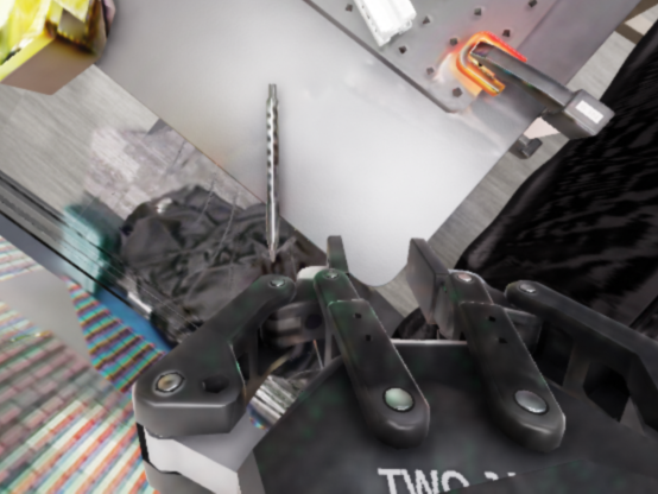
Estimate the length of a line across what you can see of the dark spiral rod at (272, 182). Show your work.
Real size ~ 14.5 cm
Endpoints: (272, 83), (272, 262)
Size in pixels = 262 - 83 = 179 px
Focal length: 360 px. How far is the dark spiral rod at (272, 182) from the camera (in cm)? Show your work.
Depth = focal length * real size / size in pixels = 360 * 14.5 / 179 = 29.2 cm
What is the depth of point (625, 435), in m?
0.070
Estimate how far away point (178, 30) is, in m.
0.300
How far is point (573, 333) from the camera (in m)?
0.101
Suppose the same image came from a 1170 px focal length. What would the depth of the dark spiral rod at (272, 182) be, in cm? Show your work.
Depth = focal length * real size / size in pixels = 1170 * 14.5 / 179 = 94.8 cm
